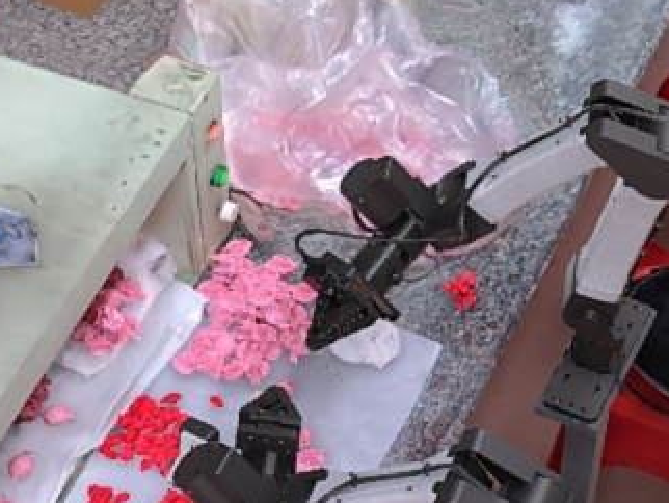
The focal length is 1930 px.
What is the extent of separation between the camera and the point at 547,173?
7.001 feet

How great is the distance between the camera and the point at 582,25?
280.8 centimetres

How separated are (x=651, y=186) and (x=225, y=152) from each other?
1.958 feet

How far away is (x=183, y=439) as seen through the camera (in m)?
2.056

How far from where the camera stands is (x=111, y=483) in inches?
89.77

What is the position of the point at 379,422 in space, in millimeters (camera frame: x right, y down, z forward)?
(54, 207, 2336)

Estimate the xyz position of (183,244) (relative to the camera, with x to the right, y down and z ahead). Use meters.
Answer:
(-0.189, -0.009, 2.438)

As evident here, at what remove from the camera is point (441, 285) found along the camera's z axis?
8.129 ft

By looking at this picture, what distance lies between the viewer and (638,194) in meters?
2.122

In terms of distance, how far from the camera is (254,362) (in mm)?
2386

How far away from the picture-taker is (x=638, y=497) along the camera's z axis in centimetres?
312.5
